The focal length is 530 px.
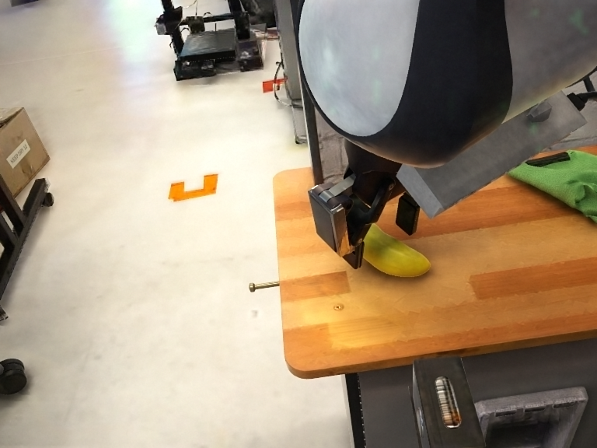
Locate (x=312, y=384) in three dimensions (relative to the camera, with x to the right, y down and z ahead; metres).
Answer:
(0.028, 0.328, 1.092)

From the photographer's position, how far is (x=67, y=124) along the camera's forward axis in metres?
2.17

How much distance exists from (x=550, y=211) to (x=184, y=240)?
3.673ft

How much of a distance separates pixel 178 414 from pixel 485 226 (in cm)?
79.3

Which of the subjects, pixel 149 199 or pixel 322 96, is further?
pixel 149 199

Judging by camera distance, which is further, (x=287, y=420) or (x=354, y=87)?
(x=287, y=420)

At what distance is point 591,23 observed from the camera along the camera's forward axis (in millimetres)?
202

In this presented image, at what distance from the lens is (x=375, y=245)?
0.50 m

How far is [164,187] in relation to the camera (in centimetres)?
171.8

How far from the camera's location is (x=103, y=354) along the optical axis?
122.9cm

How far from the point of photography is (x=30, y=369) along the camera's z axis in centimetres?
122.3

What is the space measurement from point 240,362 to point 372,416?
2.239 feet

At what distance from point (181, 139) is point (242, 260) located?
2.380ft

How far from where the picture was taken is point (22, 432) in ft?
3.61

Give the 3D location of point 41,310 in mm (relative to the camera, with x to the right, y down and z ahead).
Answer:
(-657, 221, 1366)

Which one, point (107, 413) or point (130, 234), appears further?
point (130, 234)

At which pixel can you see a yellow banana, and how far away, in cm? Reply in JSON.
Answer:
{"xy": [405, 262], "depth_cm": 48.3}

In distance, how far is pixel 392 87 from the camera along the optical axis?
0.18 metres
